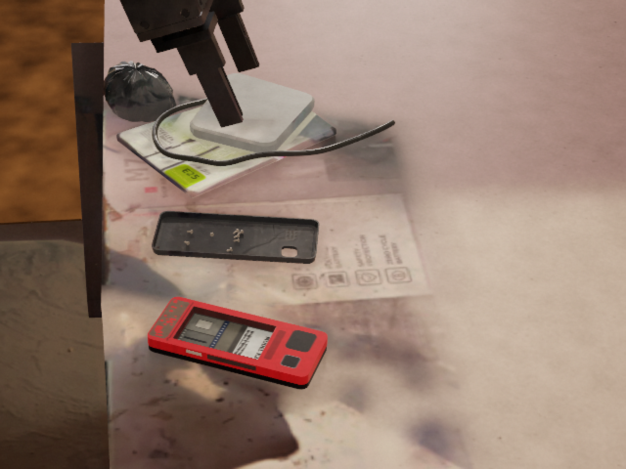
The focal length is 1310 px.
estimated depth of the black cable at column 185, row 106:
1.098 m
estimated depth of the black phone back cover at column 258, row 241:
0.967 m
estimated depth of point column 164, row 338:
0.862 m
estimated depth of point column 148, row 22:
0.792 m
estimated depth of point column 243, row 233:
0.973 m
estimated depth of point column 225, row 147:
1.059 m
